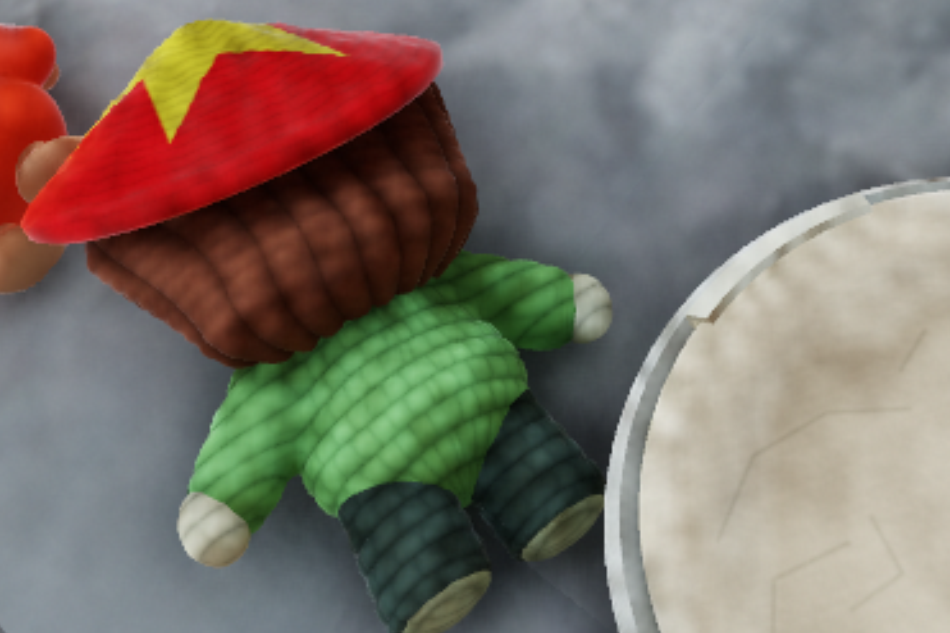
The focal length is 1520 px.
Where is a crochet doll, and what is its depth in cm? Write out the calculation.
Location: (175, 198)
Opposite edges: (148, 56), (491, 560)
Size in the image = sqrt((491 - 148)^2 + (560 - 56)^2) = 610 px
Real size: about 9.6 cm
Distance from the camera = focal length * real size / size in the image = 1520 * 9.6 / 610 = 23.9 cm
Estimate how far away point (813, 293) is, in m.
0.21
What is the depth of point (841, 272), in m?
0.21
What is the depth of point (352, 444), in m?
0.23
